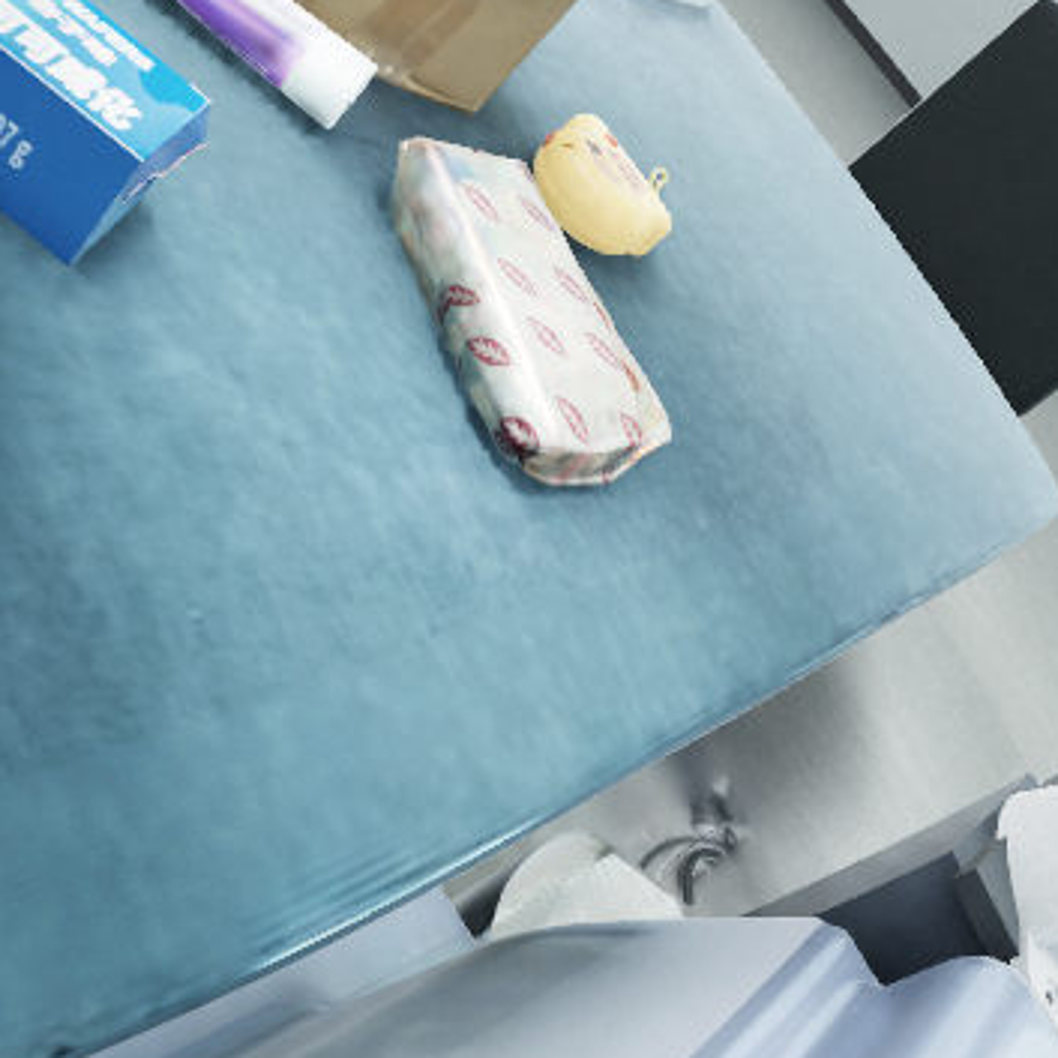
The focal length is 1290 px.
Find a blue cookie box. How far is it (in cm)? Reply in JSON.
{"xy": [25, 148], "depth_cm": 36.8}
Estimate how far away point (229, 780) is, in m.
0.31
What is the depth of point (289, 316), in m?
0.44
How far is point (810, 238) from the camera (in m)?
0.88
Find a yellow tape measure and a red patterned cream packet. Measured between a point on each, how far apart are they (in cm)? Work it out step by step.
Yellow tape measure: pixel (585, 208), depth ≈ 60.0 cm
Red patterned cream packet: pixel (531, 397), depth ≈ 45.7 cm
Gap across the image ≈ 9.9 cm
Depth gap = 60.0 - 45.7 = 14.3 cm
Total distance = √(gap across the image² + depth gap²) = √(9.9² + 14.3²) = 17.4 cm
